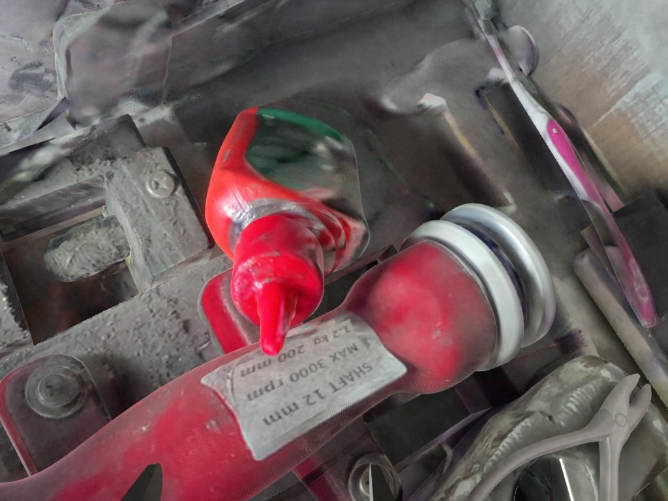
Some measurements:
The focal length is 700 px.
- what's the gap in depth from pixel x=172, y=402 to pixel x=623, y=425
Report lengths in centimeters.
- 4.6 cm.
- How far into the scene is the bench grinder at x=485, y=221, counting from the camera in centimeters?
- 23.5 cm.
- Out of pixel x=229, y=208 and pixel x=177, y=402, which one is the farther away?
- Pixel x=229, y=208.
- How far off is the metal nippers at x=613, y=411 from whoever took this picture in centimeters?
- 23.7 cm.
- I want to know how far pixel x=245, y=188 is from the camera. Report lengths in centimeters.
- 22.6 cm.
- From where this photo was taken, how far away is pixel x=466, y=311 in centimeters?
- 21.7 cm.
